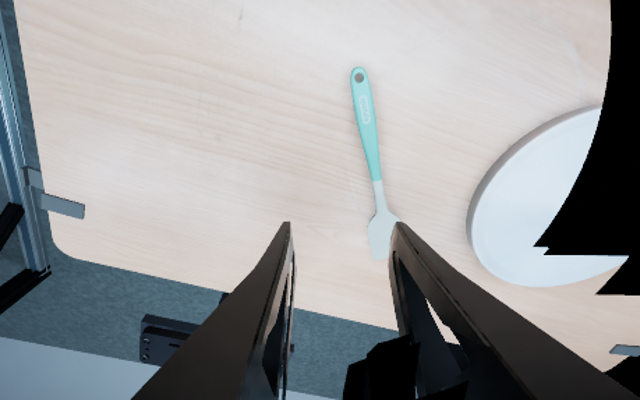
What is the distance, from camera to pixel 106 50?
0.200m

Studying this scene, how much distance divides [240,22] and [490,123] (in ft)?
0.757

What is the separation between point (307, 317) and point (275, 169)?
3.875 feet

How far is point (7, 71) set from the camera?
71.6 cm

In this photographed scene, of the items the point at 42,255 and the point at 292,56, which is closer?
the point at 292,56

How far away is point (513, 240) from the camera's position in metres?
0.286

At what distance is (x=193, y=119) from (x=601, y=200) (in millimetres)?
262

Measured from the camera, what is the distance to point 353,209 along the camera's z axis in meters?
0.276

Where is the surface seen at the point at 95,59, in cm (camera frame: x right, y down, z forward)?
(-18.7, -11.7, 20.3)

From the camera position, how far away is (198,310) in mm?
1239

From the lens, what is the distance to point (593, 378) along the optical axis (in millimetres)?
50

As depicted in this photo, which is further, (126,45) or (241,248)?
(241,248)

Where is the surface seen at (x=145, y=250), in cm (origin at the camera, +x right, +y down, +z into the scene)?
(-20.5, 5.8, 29.6)

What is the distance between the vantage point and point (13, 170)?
0.840m

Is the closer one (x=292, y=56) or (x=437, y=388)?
(x=437, y=388)

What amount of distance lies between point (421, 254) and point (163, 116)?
242mm

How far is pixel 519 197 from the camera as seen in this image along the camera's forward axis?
26.1 cm
